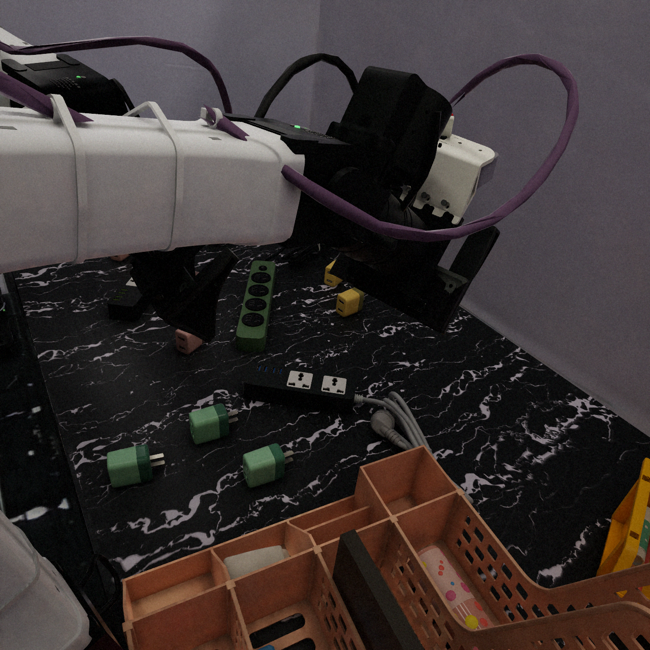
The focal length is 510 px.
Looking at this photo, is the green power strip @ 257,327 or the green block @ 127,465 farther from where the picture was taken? The green power strip
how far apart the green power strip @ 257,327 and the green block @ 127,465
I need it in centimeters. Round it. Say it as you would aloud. Thirty-one centimetres
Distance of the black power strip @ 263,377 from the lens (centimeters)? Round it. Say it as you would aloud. Seventy-two centimetres
